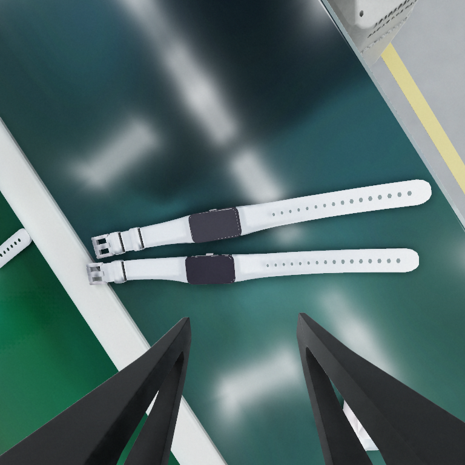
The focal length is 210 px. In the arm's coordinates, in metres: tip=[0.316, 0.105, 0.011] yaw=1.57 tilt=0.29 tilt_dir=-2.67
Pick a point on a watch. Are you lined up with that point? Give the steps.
Watch: pixel (298, 206)
Spot straight below the gripper: (253, 278)
Error right in the image ≈ 0.034 m
Error up in the image ≈ 0.058 m
Image right, in the arm's axes = (cos(yaw), sin(yaw)) = (cos(1.57), sin(1.57)) = (0.001, 1.000)
Image up, in the arm's axes = (-sin(yaw), cos(yaw)) = (-1.000, 0.001)
Move = error right * image right + error up * image up = 0.034 * (0.001, 1.000) + 0.058 * (-1.000, 0.001) = (-0.058, 0.034) m
Target = tip + move = (0.316, 0.105) + (-0.058, 0.034) = (0.258, 0.139) m
Length of the move = sqrt((-0.058)^2 + 0.034^2) = 0.067 m
Lined up (within 0.02 m)? 0.067 >= 0.02, so no
